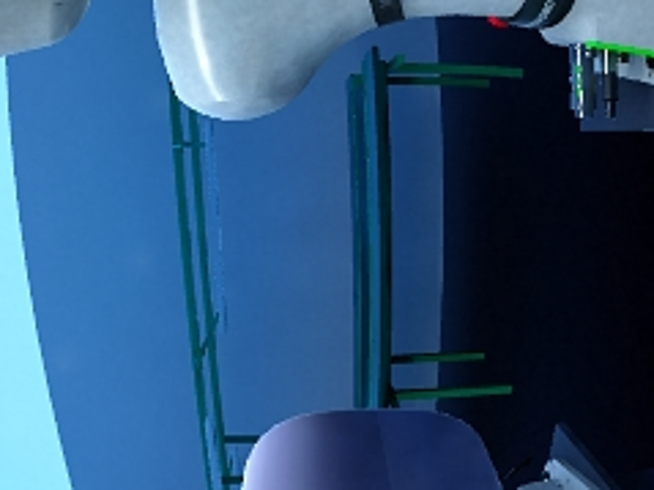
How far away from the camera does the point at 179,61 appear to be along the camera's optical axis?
0.334 m

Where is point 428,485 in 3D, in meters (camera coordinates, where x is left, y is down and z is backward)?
(-0.026, 0.058, -0.124)

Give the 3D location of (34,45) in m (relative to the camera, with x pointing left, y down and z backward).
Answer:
(0.174, -0.129, -0.289)

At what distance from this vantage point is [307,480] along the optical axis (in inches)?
4.98

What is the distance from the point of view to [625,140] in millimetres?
1601

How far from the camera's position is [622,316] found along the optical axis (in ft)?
5.406

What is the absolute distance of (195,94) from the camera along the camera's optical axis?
0.343m

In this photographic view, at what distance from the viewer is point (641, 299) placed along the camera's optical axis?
1535 mm

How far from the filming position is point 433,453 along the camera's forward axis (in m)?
0.136

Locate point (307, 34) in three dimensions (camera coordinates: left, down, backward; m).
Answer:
(0.009, -0.132, -0.327)

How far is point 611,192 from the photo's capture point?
1.711 meters

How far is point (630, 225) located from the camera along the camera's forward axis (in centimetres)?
159.9
